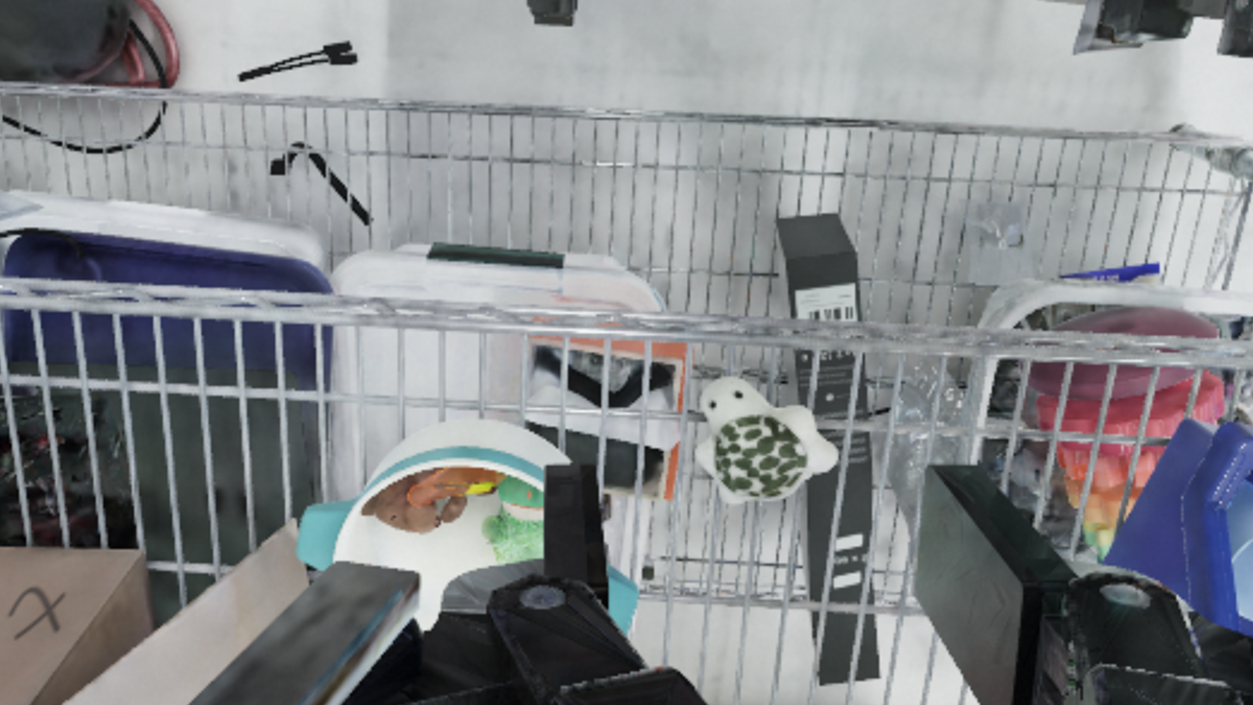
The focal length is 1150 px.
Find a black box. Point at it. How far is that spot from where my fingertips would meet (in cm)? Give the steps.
Where the fingertips would meet: pixel (754, 521), depth ≈ 17.0 cm
Black box: pixel (825, 245), depth ≈ 103.5 cm
Forward = object depth − fingertip depth = 103.5 − 17.0 = 86.5 cm
Right of the fingertips ≈ 20.5 cm
Down from the fingertips ≈ -12.6 cm
Distance = √(forward² + right² + down²) = √(86.5² + 20.5² + (-12.6)²) = 89.8 cm
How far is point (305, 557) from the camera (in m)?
0.54
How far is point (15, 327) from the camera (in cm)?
98.5
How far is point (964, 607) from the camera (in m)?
0.15
